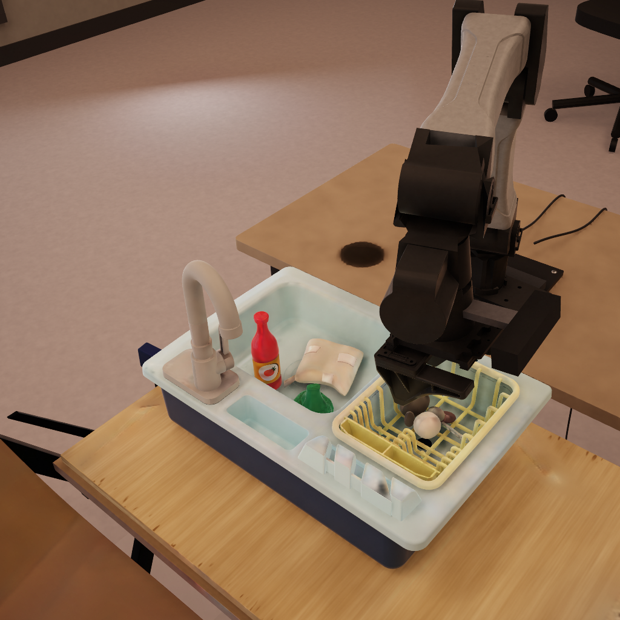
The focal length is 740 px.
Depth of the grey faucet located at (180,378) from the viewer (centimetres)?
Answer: About 83.1 cm.
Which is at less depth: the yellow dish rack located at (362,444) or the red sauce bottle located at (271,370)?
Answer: The yellow dish rack.
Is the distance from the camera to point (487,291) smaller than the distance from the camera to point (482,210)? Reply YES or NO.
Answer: NO.
